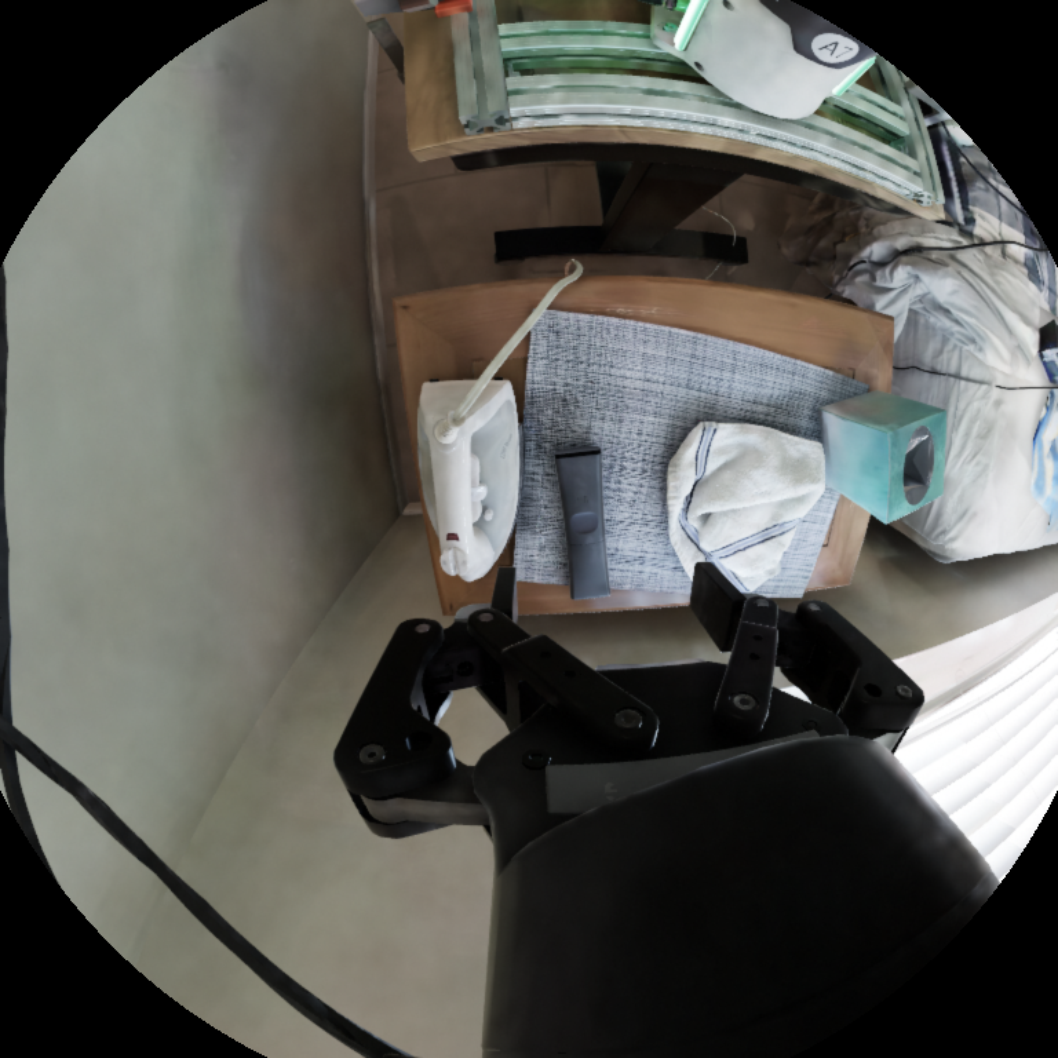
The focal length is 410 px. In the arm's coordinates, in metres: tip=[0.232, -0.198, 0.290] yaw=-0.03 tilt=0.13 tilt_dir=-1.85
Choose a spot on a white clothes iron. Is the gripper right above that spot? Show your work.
White clothes iron: pixel (491, 496)
Going straight down, the gripper lands at: (569, 431)
Gap right in the image ≈ -0.084 m
Gap up in the image ≈ -0.061 m
Image right, in the arm's axes = (cos(yaw), sin(yaw)) = (cos(-0.03), sin(-0.03)) = (1.000, -0.030)
Image up, in the arm's axes = (-sin(yaw), cos(yaw)) = (0.030, 1.000)
Move = gap right * image right + gap up * image up = -0.084 * (1.000, -0.030) + (-0.061) * (0.030, 1.000) = (-0.086, -0.058) m
Target = tip + move = (0.232, -0.198) + (-0.086, -0.058) = (0.146, -0.256) m
Length of the move = sqrt((-0.086)^2 + (-0.058)^2) = 0.104 m
Lined up (within 0.02 m)? 0.104 >= 0.02, so no
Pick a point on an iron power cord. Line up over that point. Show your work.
Iron power cord: pixel (456, 415)
Going straight down, the gripper lands at: (569, 431)
Gap right in the image ≈ -0.088 m
Gap up in the image ≈ 0.046 m
Image right, in the arm's axes = (cos(yaw), sin(yaw)) = (cos(-0.03), sin(-0.03)) = (1.000, -0.030)
Image up, in the arm's axes = (-sin(yaw), cos(yaw)) = (0.030, 1.000)
Move = gap right * image right + gap up * image up = -0.088 * (1.000, -0.030) + 0.046 * (0.030, 1.000) = (-0.087, 0.049) m
Target = tip + move = (0.232, -0.198) + (-0.087, 0.049) = (0.145, -0.149) m
Length of the move = sqrt((-0.087)^2 + 0.049^2) = 0.100 m
Lined up already (within 0.02 m)? 0.100 >= 0.02, so no
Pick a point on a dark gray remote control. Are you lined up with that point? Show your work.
Dark gray remote control: pixel (580, 481)
Going straight down, the gripper lands at: (569, 431)
Gap right in the image ≈ 0.011 m
Gap up in the image ≈ -0.050 m
Image right, in the arm's axes = (cos(yaw), sin(yaw)) = (cos(-0.03), sin(-0.03)) = (1.000, -0.030)
Image up, in the arm's axes = (-sin(yaw), cos(yaw)) = (0.030, 1.000)
Move = gap right * image right + gap up * image up = 0.011 * (1.000, -0.030) + (-0.050) * (0.030, 1.000) = (0.009, -0.050) m
Target = tip + move = (0.232, -0.198) + (0.009, -0.050) = (0.241, -0.248) m
Length of the move = sqrt(0.009^2 + (-0.050)^2) = 0.051 m
Lined up (within 0.02 m)? 0.051 >= 0.02, so no
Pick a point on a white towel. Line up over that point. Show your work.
White towel: pixel (732, 489)
Going straight down, the gripper lands at: (569, 431)
Gap right in the image ≈ 0.192 m
Gap up in the image ≈ -0.057 m
Image right, in the arm's axes = (cos(yaw), sin(yaw)) = (cos(-0.03), sin(-0.03)) = (1.000, -0.030)
Image up, in the arm's axes = (-sin(yaw), cos(yaw)) = (0.030, 1.000)
Move = gap right * image right + gap up * image up = 0.192 * (1.000, -0.030) + (-0.057) * (0.030, 1.000) = (0.190, -0.063) m
Target = tip + move = (0.232, -0.198) + (0.190, -0.063) = (0.422, -0.261) m
Length of the move = sqrt(0.190^2 + (-0.063)^2) = 0.200 m
Lined up already (within 0.02 m)? 0.200 >= 0.02, so no
